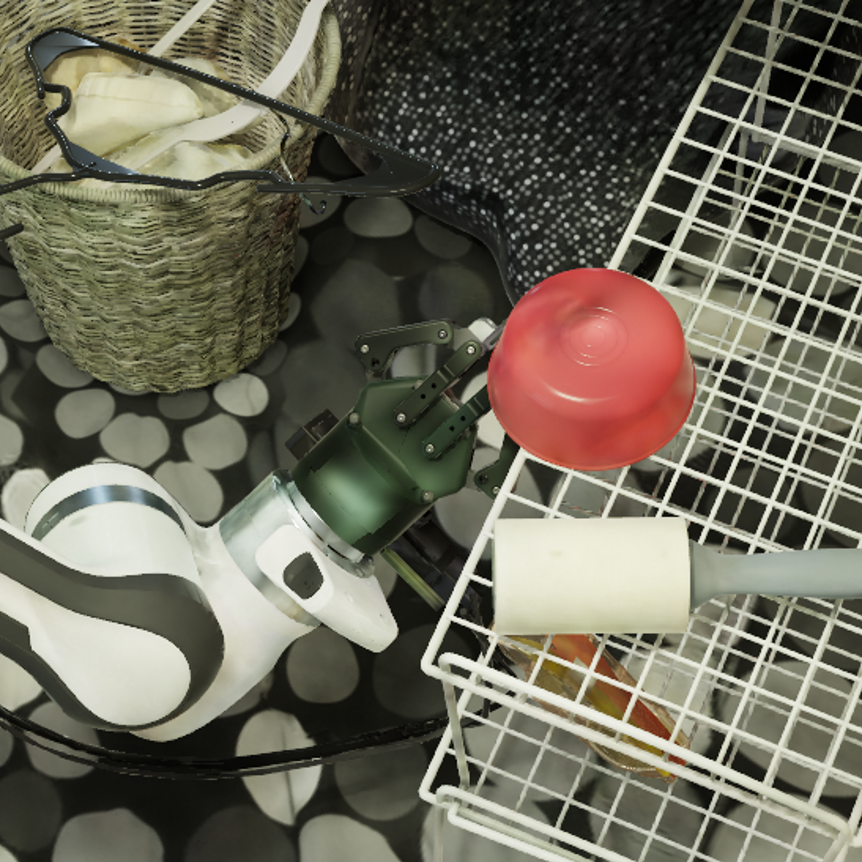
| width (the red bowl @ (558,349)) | 0.12 meters. |
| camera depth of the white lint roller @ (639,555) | 1.17 meters. |
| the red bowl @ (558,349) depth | 1.25 meters. |
